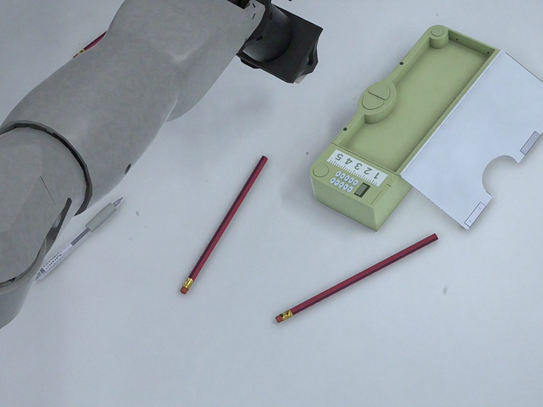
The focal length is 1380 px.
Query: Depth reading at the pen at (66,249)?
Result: Approximately 1.52 metres
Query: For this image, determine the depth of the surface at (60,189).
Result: Approximately 1.06 metres
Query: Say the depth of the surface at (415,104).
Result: Approximately 1.54 metres
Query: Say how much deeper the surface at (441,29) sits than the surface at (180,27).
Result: Approximately 0.35 metres
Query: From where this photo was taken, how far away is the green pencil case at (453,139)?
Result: Approximately 1.49 metres
